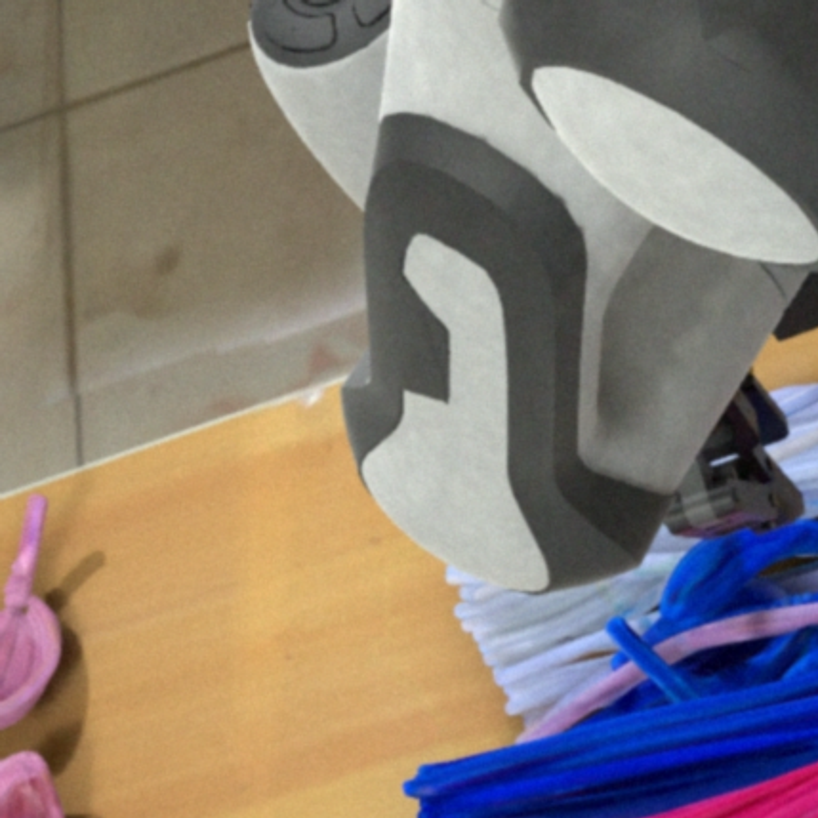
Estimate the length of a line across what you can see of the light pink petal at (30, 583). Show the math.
Actual size ~ 8.8 cm
Edges: (30, 498), (30, 709)
Size in the image = 709 - 498 = 211 px
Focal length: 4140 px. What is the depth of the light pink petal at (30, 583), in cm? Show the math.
Depth = focal length * actual size / size in the image = 4140 * 8.8 / 211 = 172.7 cm
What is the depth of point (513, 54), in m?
0.814
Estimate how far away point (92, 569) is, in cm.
168.9
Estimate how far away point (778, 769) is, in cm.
146.0
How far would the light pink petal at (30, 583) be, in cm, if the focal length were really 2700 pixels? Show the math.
Depth = focal length * actual size / size in the image = 2700 * 8.8 / 211 = 112.6 cm
